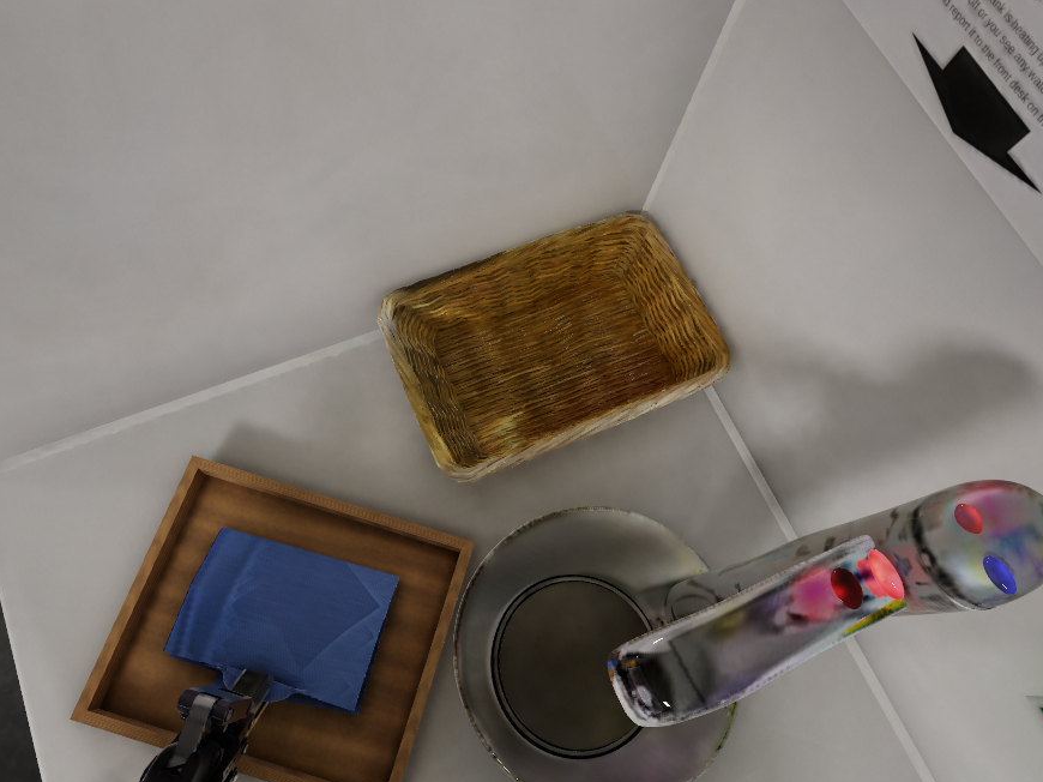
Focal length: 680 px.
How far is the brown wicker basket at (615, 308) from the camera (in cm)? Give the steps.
Real span ≈ 24.8 cm
Opposite edges: (407, 397), (690, 283)
Span in the image = √((690 − 407)² + (397 − 283)²) = 305 px
Depth = focal length × real span ÷ span in the image = 680 × 24.8 ÷ 305 = 55.3 cm
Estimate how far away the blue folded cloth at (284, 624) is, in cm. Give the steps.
Real span ≈ 13.8 cm
Opposite edges: (185, 595), (376, 652)
Span in the image = √((376 − 185)² + (652 − 595)²) = 199 px
Depth = focal length × real span ÷ span in the image = 680 × 13.8 ÷ 199 = 47.2 cm
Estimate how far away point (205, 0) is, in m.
0.274
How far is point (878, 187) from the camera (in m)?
0.360
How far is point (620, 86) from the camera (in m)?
0.426
